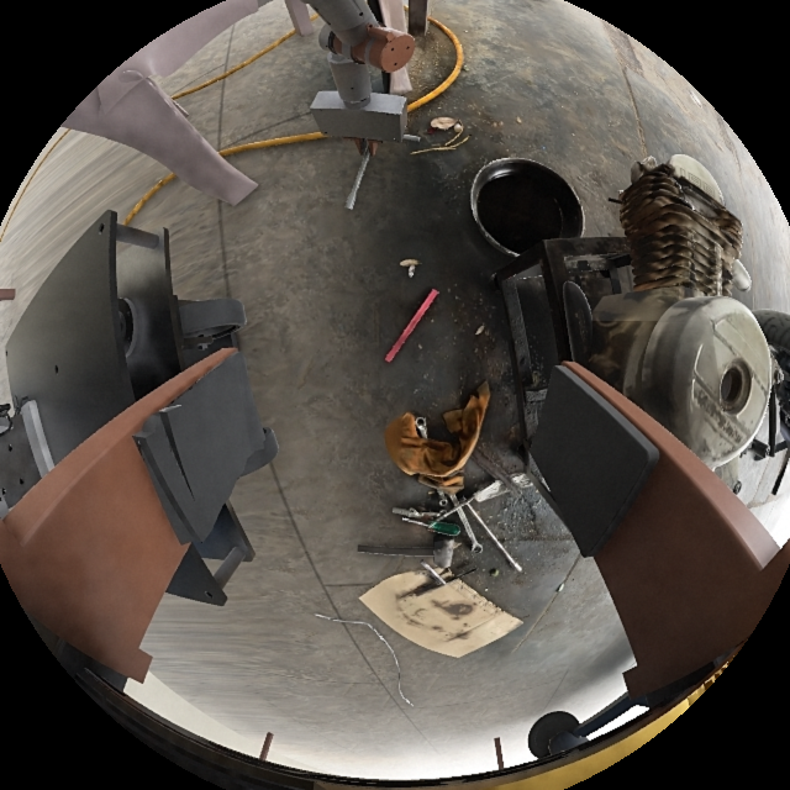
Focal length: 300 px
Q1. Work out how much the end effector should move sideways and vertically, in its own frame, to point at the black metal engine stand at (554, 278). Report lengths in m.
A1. Right by 0.178 meters and up by 0.025 meters

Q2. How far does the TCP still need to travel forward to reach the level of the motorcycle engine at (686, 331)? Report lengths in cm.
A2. 7.3 centimeters

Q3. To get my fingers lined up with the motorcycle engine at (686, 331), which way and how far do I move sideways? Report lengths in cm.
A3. Right by 19.0 centimeters

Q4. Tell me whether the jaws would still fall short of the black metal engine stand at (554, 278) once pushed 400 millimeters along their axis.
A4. Nope

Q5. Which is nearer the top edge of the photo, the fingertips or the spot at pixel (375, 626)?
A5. The fingertips

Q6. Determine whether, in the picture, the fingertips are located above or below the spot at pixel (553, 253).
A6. Below

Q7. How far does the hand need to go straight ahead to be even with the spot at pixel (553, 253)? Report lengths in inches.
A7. 10.6 inches

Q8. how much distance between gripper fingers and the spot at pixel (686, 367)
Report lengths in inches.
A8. 7.7 inches

